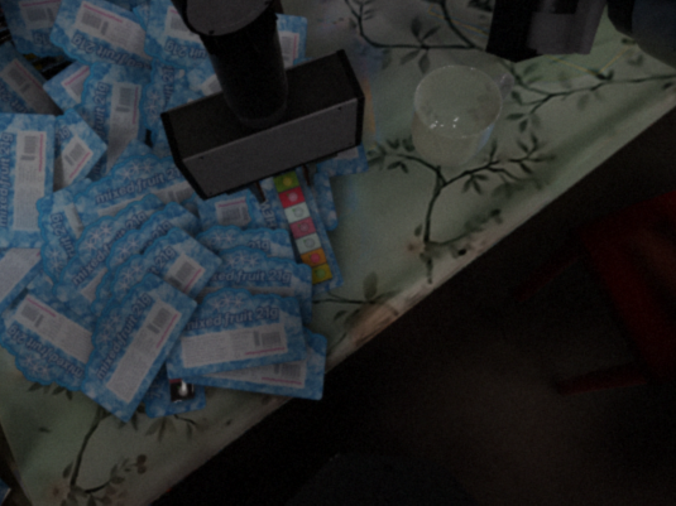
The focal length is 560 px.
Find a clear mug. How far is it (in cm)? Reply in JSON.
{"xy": [461, 116], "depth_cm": 64.5}
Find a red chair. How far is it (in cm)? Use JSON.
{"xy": [643, 240], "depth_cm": 87.4}
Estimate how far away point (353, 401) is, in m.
1.260
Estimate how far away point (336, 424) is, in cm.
124.7
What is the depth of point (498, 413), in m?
1.213
